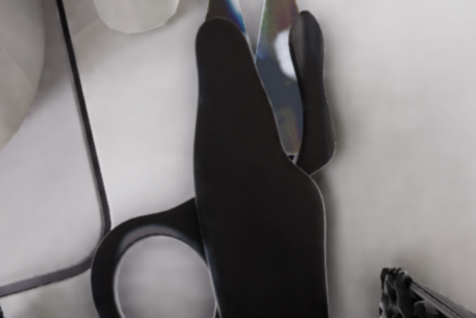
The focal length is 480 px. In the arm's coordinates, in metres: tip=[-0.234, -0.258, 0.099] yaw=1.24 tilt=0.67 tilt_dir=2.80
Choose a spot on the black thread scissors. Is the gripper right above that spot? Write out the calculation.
Black thread scissors: pixel (237, 185)
Where the gripper would land: (189, 299)
Offset right in the picture: about 0.011 m
Offset up in the picture: about 0.023 m
Picture right, in the arm's axes = (cos(yaw), sin(yaw)) = (cos(1.24), sin(1.24)) = (0.325, 0.946)
Picture up, in the arm's axes = (-sin(yaw), cos(yaw)) = (-0.946, 0.325)
Move = offset right * picture right + offset up * picture up = 0.011 * (0.325, 0.946) + 0.023 * (-0.946, 0.325) = (-0.018, 0.018) m
Goal = tip + move = (-0.234, -0.258) + (-0.018, 0.018) = (-0.252, -0.240) m
Length of the move = sqrt((-0.018)^2 + 0.018^2) = 0.025 m
Lined up (within 0.02 m)? 0.025 >= 0.02, so no
